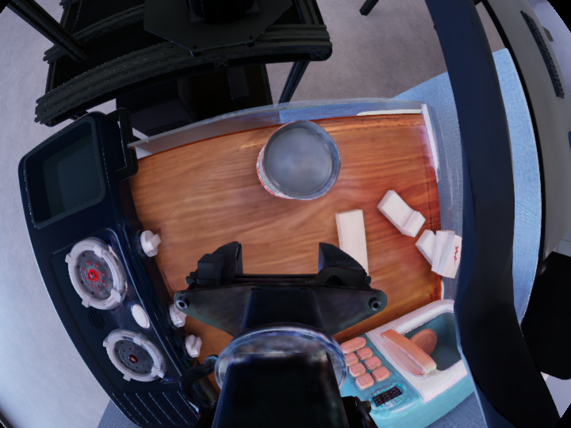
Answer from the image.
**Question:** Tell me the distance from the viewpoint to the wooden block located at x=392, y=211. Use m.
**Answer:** I'd estimate 0.286 m.

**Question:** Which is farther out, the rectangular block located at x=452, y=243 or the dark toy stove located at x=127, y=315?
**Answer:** I'd go with the rectangular block.

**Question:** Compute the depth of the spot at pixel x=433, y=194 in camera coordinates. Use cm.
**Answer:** The spot at pixel x=433, y=194 sits about 31.2 cm away.

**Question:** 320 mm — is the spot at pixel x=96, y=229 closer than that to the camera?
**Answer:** Yes.

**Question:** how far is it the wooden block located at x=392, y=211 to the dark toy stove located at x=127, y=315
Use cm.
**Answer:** It's about 35.0 cm.

